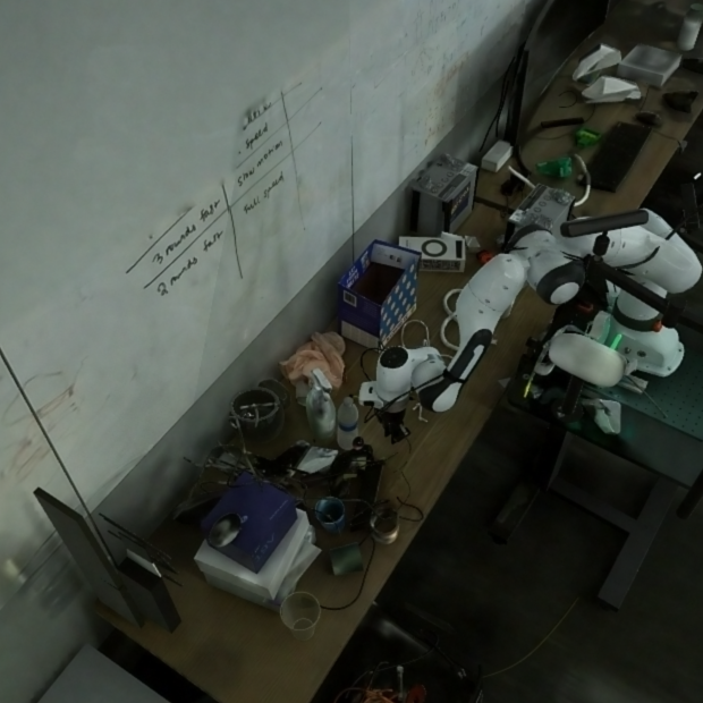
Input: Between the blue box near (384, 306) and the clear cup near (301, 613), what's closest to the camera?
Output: The clear cup
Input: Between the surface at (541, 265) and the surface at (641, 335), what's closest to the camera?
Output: The surface at (541, 265)
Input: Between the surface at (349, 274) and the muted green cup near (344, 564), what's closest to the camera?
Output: The muted green cup near (344, 564)
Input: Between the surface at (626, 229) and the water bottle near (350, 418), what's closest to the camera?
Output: The surface at (626, 229)
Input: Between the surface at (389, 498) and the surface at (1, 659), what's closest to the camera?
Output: The surface at (1, 659)
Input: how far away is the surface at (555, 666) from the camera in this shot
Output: 2.49 m
